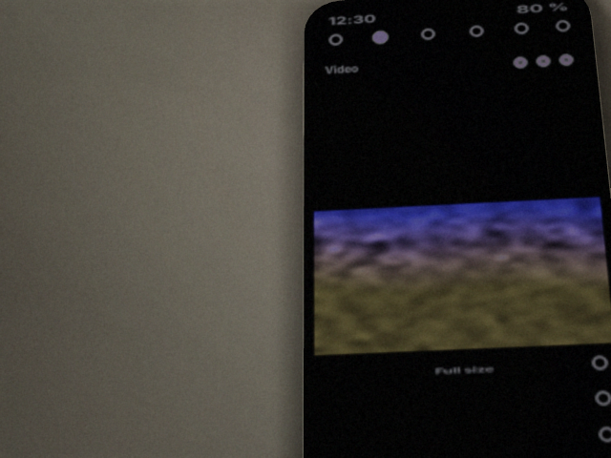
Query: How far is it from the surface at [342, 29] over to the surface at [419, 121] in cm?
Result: It's about 3.7 cm.
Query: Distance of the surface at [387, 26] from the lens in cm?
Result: The depth is 41.6 cm.
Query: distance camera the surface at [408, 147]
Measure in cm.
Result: Around 39.8 cm.
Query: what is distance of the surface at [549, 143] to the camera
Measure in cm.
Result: The depth is 39.4 cm.
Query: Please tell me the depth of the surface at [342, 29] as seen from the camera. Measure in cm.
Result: 41.8 cm from the camera.
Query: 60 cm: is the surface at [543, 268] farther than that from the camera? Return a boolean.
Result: False
